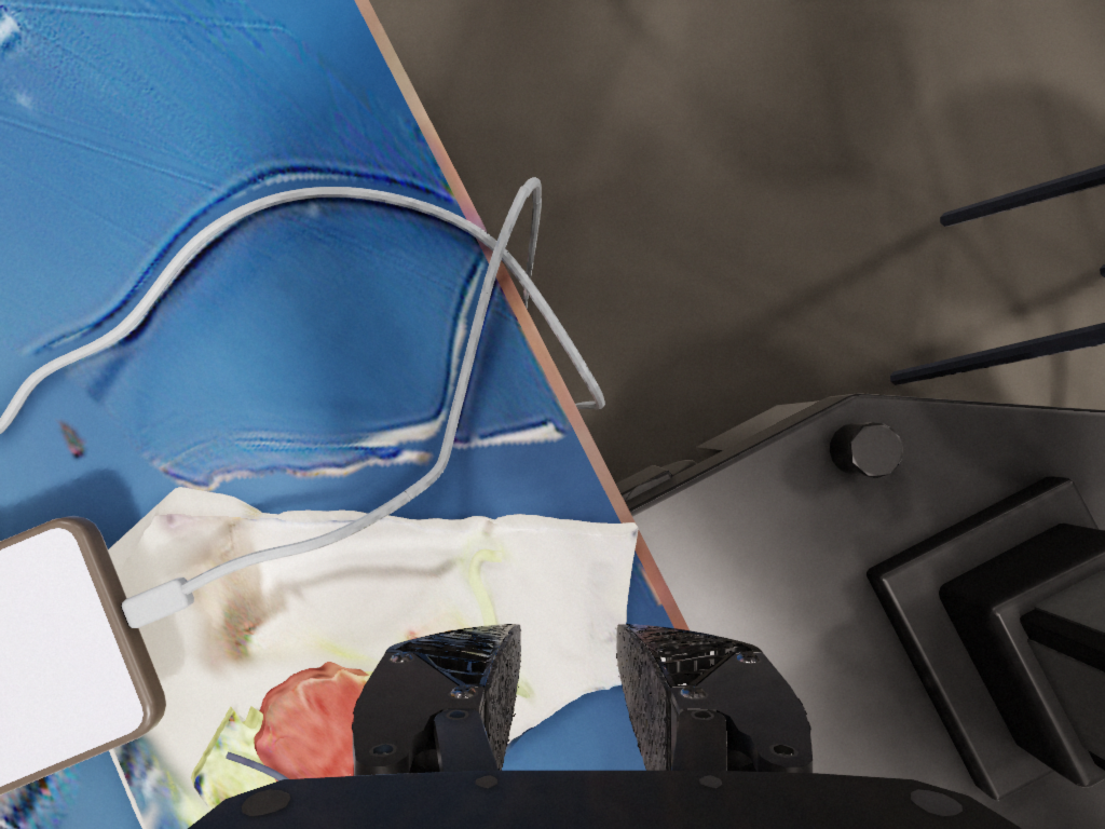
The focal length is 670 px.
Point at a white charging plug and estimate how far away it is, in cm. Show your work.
Pixel: (145, 608)
Opposite edges: (125, 616), (182, 592)
Span in pixels = √((182 - 125)² + (616 - 592)²) = 62 px
Physical span ≈ 1.9 cm
Distance = focal length · physical span / span in pixels = 670 · 1.9 / 62 = 20.5 cm
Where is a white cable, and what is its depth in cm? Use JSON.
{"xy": [180, 259], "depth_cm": 24.2}
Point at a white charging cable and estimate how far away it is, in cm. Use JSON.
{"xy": [501, 245], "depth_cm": 23.5}
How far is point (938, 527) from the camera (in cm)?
68.6
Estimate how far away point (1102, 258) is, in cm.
98.7
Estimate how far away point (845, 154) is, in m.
0.991
